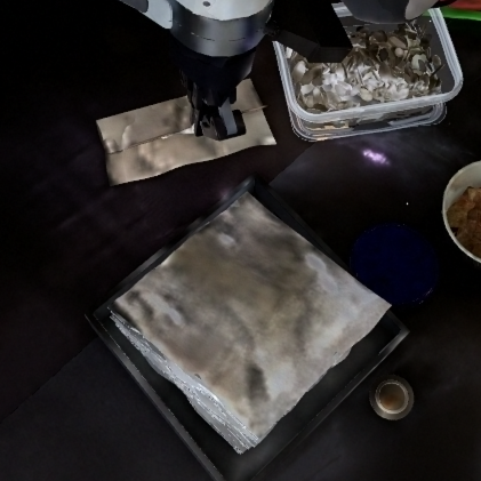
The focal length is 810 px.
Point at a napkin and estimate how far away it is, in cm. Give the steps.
Position in the image: (261, 326)
Edges: (179, 246), (325, 372)
Span in the image = √((325 − 179)² + (372 − 246)²) = 193 px
Actual span ≈ 16.9 cm
Depth = focal length × actual span / span in the image = 810 × 16.9 / 193 = 70.9 cm
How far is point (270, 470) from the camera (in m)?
0.69
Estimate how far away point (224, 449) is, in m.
0.72
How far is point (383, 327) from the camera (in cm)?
78.3
